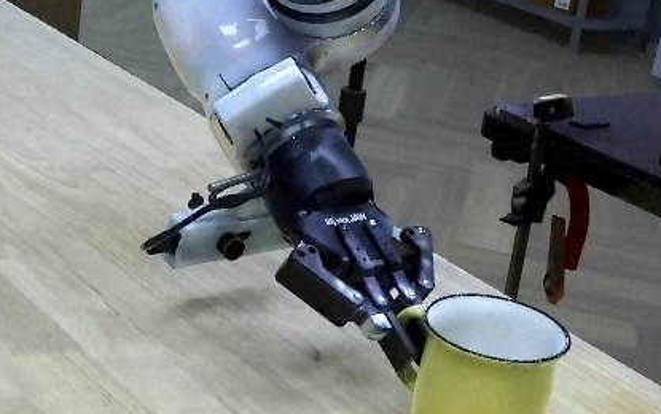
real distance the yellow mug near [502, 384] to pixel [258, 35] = 0.320 m
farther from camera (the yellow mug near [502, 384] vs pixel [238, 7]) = Pixel [238, 7]
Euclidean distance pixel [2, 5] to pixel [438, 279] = 0.950 m
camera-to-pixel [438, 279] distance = 1.221 m
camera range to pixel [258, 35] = 1.033 m
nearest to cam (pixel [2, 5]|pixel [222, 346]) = Pixel [222, 346]
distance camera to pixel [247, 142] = 0.994 m
